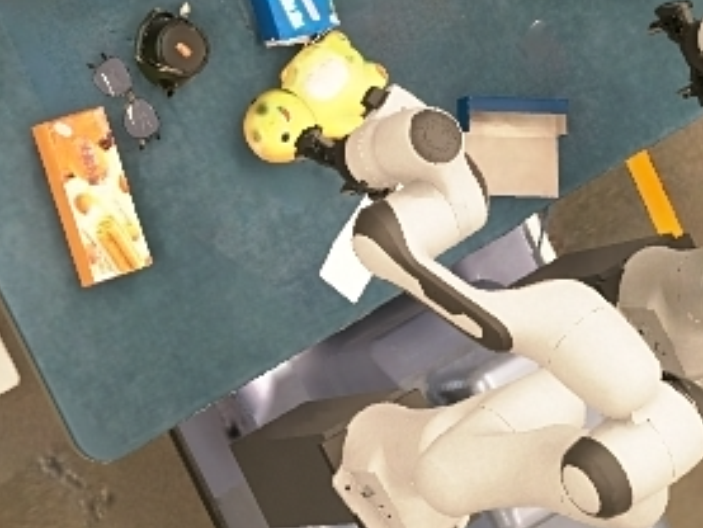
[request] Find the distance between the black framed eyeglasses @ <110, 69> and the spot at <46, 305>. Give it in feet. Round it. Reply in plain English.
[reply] About 1 ft, straight-line.
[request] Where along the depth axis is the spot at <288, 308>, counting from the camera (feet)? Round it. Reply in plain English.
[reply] Roughly 15 ft.
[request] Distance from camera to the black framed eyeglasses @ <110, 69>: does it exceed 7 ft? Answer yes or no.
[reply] Yes
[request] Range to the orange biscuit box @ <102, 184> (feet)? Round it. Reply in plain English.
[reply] 15 ft.
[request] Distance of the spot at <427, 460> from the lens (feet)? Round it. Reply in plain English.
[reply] The depth is 14 ft.
